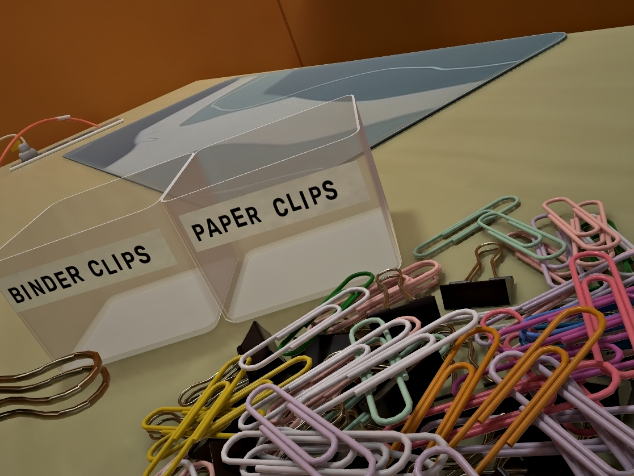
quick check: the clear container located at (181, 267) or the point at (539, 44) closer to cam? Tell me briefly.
Going with the clear container located at (181, 267).

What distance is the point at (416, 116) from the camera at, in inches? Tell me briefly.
The camera is 15.5 inches from the point at (416, 116).

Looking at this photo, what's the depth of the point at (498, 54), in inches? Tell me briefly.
I'd say 18.4 inches.

